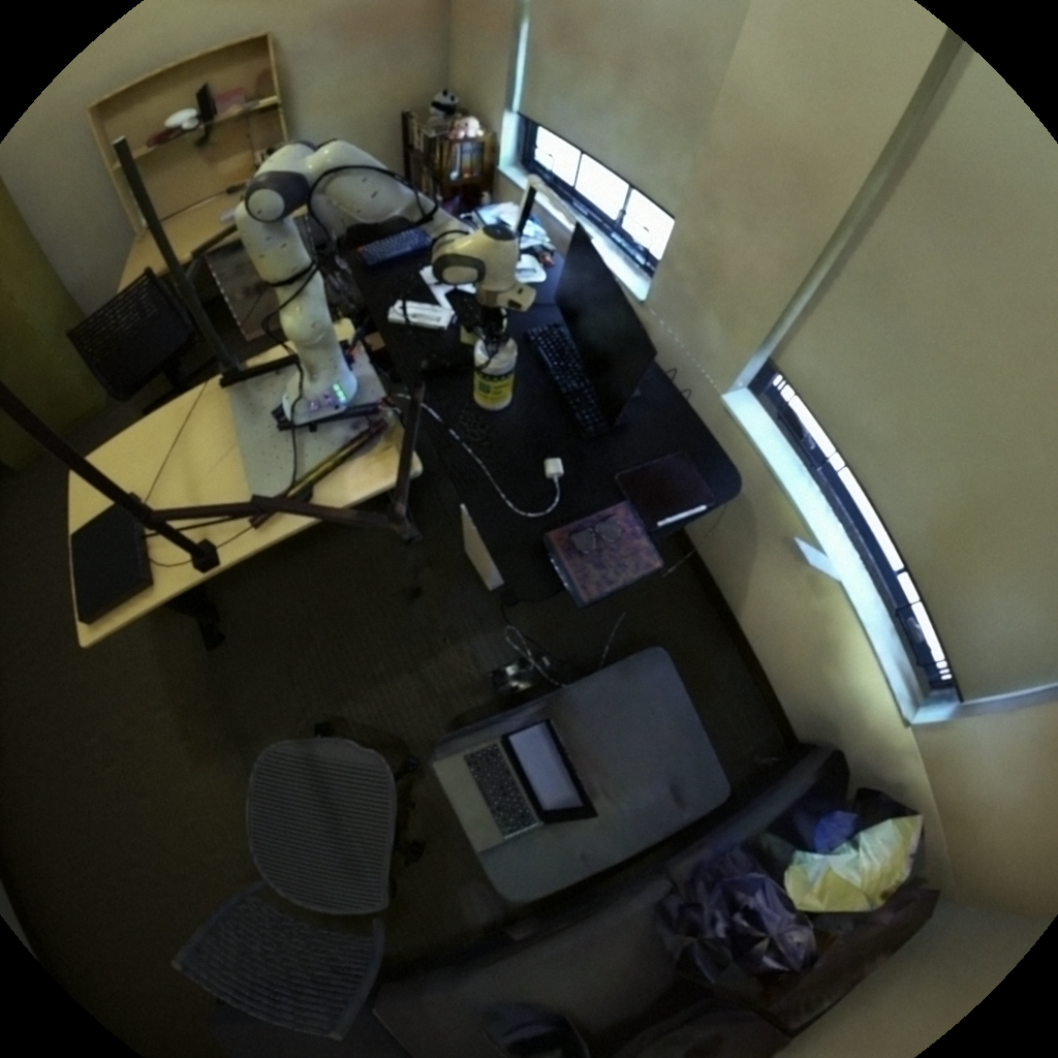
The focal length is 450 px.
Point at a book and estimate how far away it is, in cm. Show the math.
Pixel: (630, 553)
Opposite edges: (558, 573), (644, 530)
Span in pixels = √((644 − 558)² + (573 − 530)²) = 96 px
Physical span ≈ 24.6 cm
Distance = focal length × physical span ÷ span in pixels = 450 × 24.6 ÷ 96 = 115.3 cm
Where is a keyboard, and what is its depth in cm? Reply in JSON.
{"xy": [396, 251], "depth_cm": 147.7}
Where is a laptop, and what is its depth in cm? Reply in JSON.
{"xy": [523, 787], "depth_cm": 114.2}
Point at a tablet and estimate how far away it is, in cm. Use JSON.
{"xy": [655, 491], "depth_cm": 120.4}
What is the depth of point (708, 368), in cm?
134.6
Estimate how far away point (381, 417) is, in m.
1.146
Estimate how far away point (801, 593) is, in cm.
133.0
